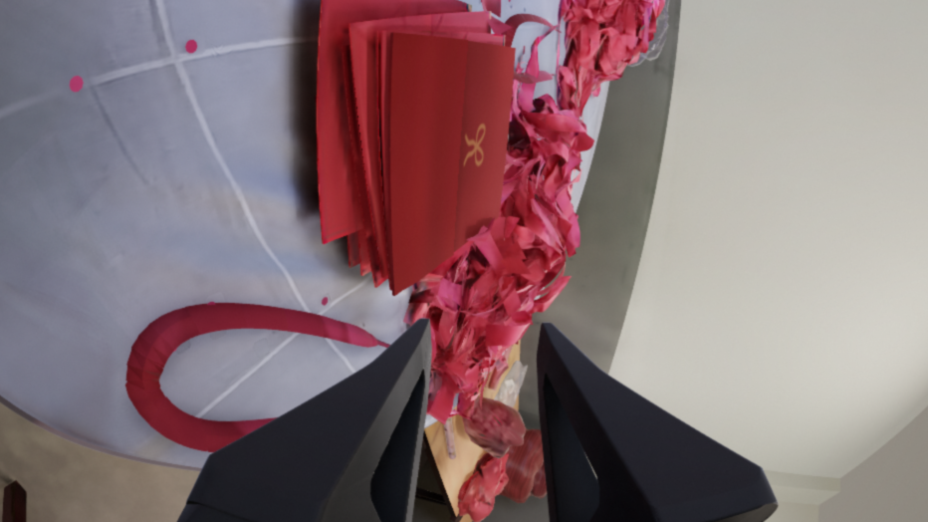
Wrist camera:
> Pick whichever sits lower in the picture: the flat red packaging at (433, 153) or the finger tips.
The finger tips are lower in the picture.
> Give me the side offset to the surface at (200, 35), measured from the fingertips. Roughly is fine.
The sideways correction needed to align the end effector with the surface at (200, 35) is 12 centimetres to the left.
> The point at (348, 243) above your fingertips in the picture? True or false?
True.
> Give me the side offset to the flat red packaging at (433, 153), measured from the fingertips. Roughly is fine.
The sideways correction needed to align the end effector with the flat red packaging at (433, 153) is 3 centimetres to the left.
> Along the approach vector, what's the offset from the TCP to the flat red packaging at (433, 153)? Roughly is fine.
Projected onto the approach axis, the distance from the fingertips to the flat red packaging at (433, 153) comes to 13 centimetres.
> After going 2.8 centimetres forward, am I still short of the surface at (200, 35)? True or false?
true
